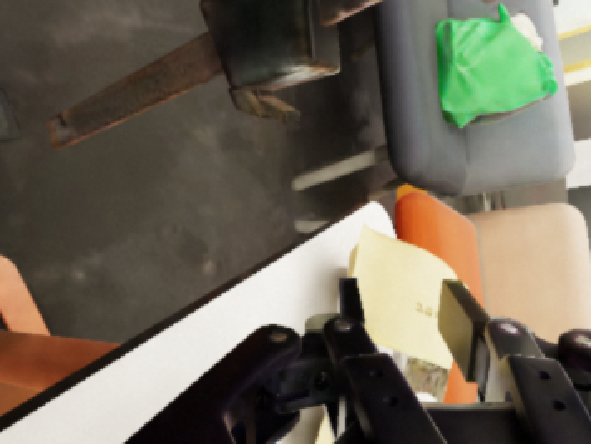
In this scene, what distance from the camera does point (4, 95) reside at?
63.6cm

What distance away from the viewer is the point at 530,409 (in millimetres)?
78

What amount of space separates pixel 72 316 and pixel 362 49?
1.57m

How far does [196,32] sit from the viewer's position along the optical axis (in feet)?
3.60

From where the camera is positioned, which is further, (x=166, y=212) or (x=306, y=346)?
(x=166, y=212)

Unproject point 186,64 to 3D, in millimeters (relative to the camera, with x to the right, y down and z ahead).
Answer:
(-43, -62, 169)

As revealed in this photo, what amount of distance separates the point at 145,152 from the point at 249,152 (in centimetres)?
35.0

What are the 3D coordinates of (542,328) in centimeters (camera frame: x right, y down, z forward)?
(81.7, 35.2, 132.7)

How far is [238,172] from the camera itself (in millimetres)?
1155

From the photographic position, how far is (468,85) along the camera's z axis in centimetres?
124.2

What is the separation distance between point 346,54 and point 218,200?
43.94 inches

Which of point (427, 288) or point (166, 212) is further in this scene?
point (166, 212)

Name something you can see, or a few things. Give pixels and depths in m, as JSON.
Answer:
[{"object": "green bag", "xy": [477, 72], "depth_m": 1.249}]

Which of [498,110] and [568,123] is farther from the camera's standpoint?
[568,123]

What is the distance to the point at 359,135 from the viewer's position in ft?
6.08

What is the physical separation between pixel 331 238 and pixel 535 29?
1563 mm

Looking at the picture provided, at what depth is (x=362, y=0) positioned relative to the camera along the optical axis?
0.404 ft

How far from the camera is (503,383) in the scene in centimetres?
9.5
